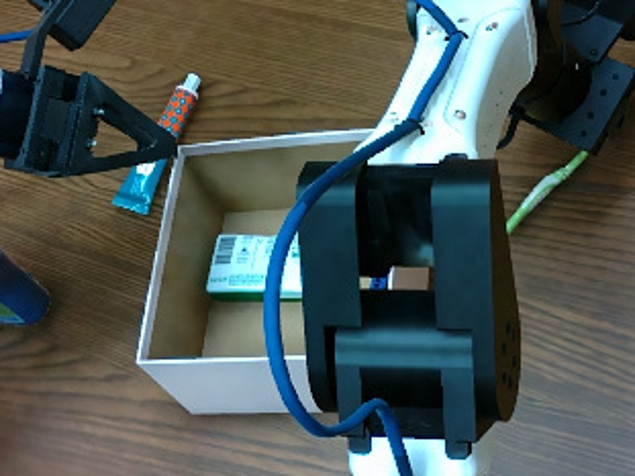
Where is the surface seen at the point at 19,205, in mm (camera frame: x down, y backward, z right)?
(-30, -1122, -274)

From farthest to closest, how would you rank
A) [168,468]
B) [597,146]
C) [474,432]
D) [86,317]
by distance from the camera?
[86,317] → [168,468] → [597,146] → [474,432]

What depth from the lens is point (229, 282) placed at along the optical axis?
0.97m

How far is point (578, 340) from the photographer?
0.89 meters

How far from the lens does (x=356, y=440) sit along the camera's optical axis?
0.57 m

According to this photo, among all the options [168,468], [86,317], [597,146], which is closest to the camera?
[597,146]

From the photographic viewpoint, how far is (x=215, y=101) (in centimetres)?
111.2

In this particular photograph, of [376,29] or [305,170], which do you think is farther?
[376,29]

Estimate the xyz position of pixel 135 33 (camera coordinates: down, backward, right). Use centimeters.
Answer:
(-19.8, -118.6, -17.6)

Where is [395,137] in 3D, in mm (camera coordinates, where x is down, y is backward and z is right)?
(-46, -560, 35)

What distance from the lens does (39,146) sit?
2.506 ft

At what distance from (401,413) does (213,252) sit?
1.529 feet

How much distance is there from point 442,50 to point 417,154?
10.0 cm

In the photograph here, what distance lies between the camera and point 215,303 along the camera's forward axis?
1.00m

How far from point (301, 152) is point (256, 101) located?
16.6 centimetres

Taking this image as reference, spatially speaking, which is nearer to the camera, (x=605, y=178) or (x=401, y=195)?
(x=401, y=195)

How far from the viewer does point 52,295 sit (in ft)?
3.48

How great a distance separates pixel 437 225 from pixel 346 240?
44 millimetres

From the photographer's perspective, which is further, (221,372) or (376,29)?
(376,29)

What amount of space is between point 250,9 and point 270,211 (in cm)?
23.3

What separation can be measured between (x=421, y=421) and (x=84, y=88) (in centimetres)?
33.8

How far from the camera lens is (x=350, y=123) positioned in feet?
3.45

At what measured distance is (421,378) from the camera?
1.830 feet
